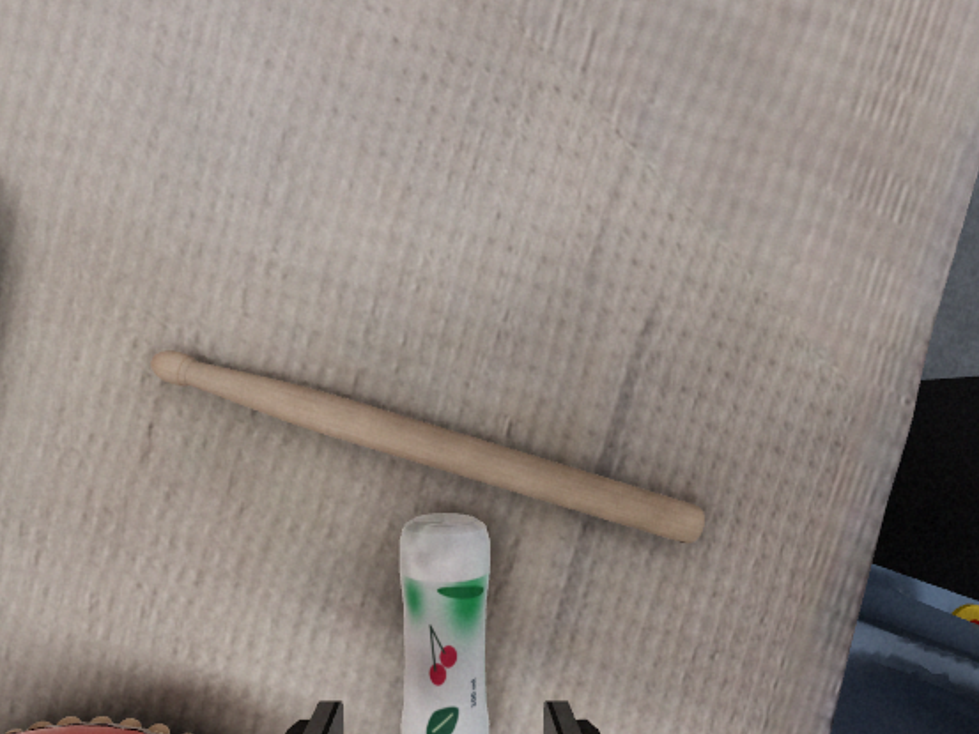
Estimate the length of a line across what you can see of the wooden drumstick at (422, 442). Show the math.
True size ≈ 23.0 cm
Endpoints: (152, 360), (702, 528)
Apparent size = sqrt((702 - 152)^2 + (528 - 360)^2) = 575 px
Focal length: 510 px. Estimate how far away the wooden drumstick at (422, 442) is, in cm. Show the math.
Depth = focal length * true size / apparent size = 510 * 23.0 / 575 = 20.4 cm
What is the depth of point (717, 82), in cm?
21.2
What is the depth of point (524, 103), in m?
0.21
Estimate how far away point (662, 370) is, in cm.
21.5
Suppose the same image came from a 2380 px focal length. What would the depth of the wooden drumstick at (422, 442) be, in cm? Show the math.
Depth = focal length * true size / apparent size = 2380 * 23.0 / 575 = 95.2 cm
